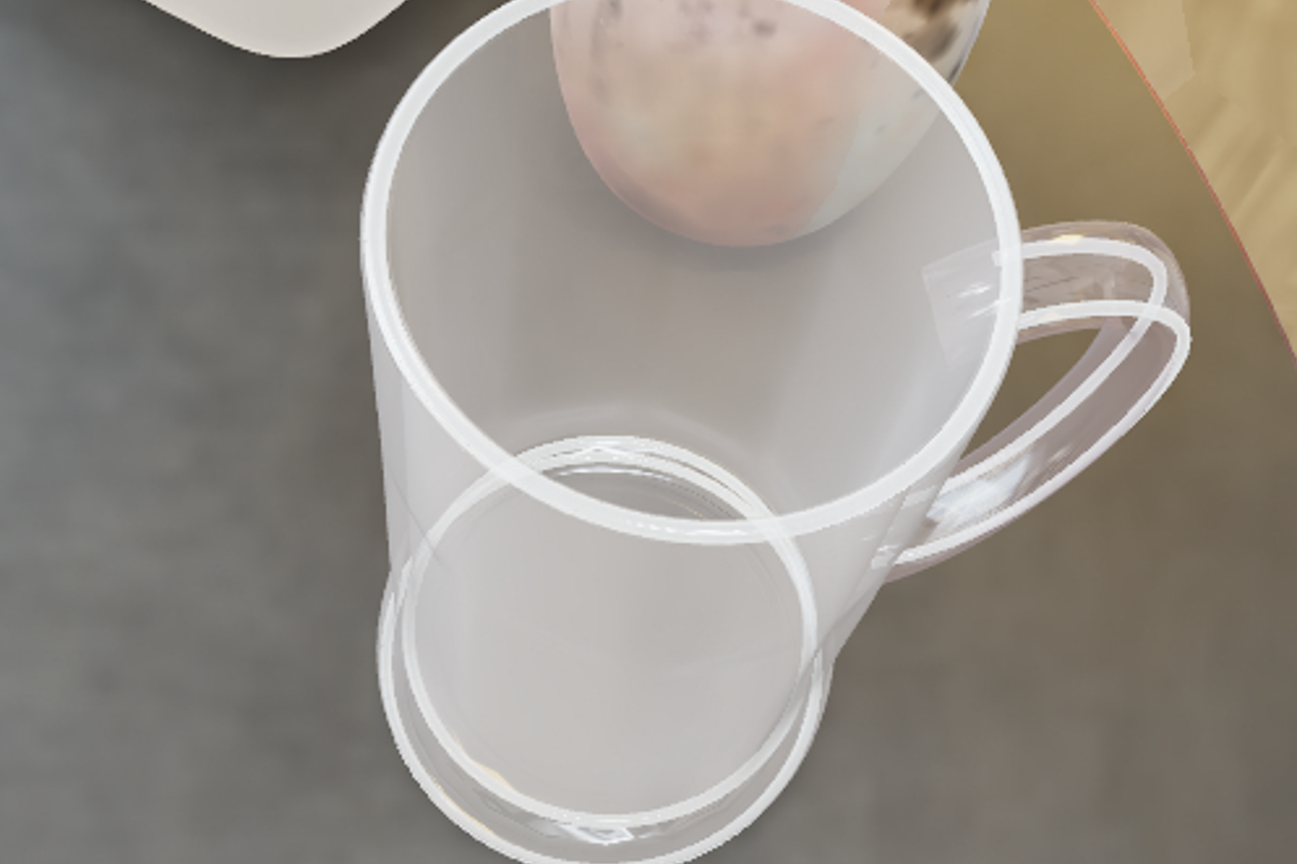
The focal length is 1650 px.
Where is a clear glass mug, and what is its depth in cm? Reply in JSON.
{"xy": [640, 285], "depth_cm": 29.9}
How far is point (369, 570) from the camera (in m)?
0.360
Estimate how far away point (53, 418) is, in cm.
36.8
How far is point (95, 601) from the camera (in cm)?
35.1
